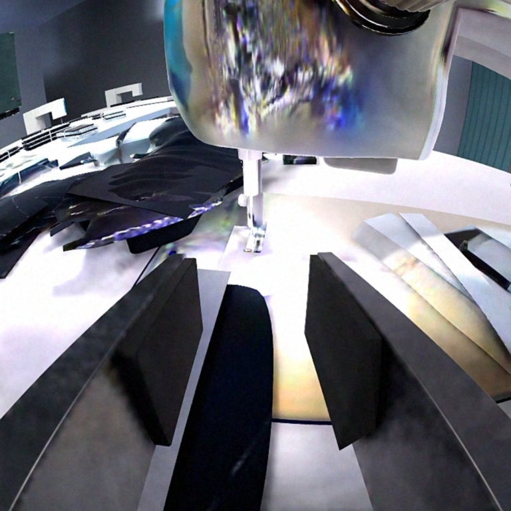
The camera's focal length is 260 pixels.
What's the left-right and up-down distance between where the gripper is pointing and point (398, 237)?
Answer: 88 mm to the right; 0 mm up
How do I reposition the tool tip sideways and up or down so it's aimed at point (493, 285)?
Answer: 137 mm to the right; 16 mm down
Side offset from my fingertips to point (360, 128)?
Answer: 34 mm to the right
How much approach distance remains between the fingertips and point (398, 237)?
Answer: 74 mm
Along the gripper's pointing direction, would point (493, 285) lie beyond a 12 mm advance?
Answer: Yes
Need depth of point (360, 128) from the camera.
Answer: 72 mm
